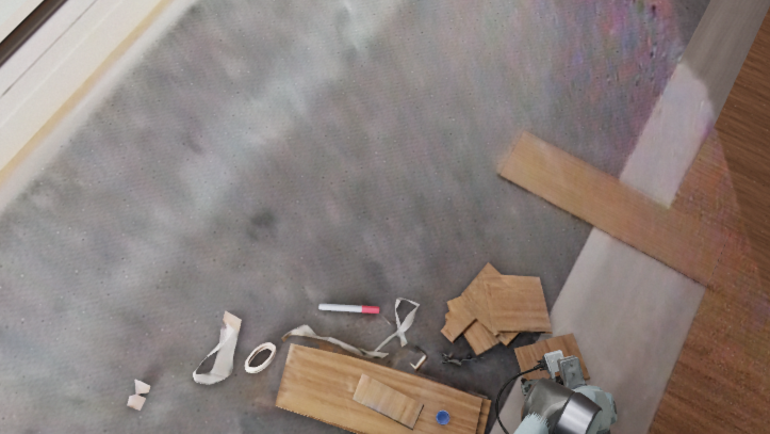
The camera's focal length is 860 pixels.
Estimate the physical length of the wood plank at (584, 181) from the picture. Give it in metres. Answer: 0.58 m
Pick the nearer of the wood offcut strip at (394, 408) and the wood plank at (584, 181). Answer: the wood offcut strip
